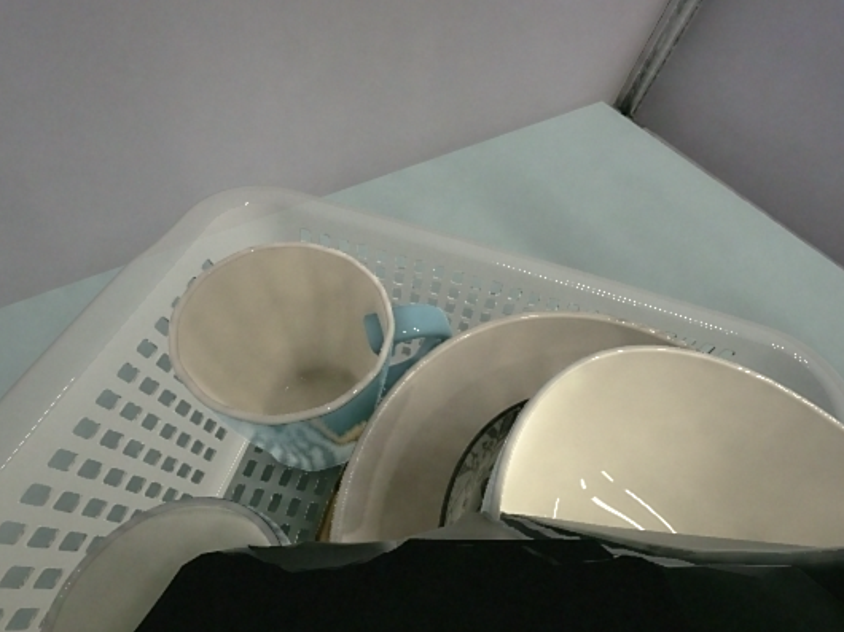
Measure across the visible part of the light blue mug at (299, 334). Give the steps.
True size ≈ 8.4 cm
Edges: (224, 424), (361, 262)
Size in the image = √((361 − 224)² + (424 − 262)²) = 212 px
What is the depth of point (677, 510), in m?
0.13
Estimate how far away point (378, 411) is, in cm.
14.1
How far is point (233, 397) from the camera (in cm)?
18.0
